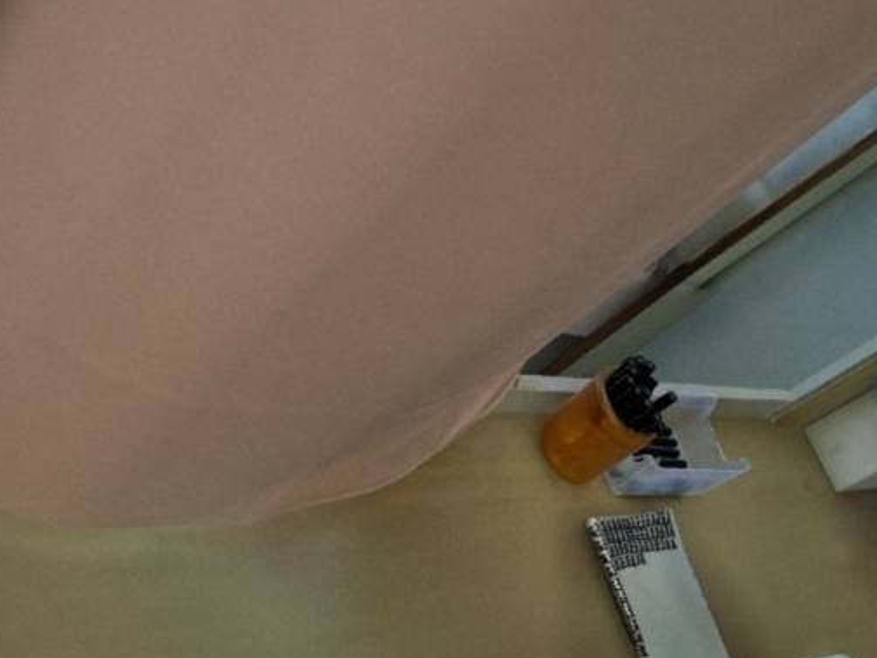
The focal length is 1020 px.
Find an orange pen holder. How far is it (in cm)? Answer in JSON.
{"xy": [572, 452], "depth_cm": 114.5}
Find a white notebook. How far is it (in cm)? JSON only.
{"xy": [672, 613], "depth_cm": 115.9}
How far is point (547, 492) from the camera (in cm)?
114.9
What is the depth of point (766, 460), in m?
1.521
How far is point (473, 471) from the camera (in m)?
1.085
